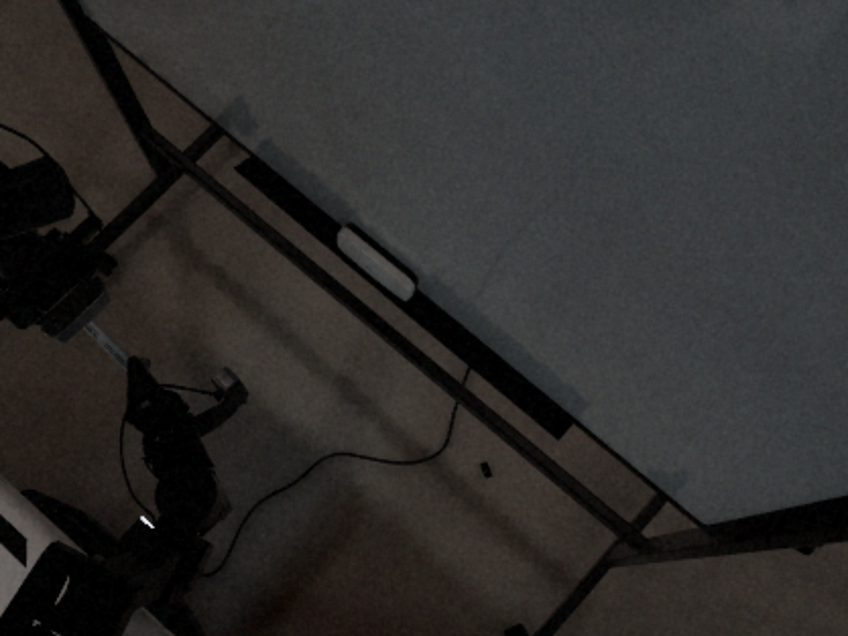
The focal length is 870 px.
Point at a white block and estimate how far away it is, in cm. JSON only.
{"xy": [401, 285], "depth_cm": 117.3}
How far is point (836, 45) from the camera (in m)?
0.409
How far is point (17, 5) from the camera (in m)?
2.301
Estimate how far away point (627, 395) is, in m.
0.942
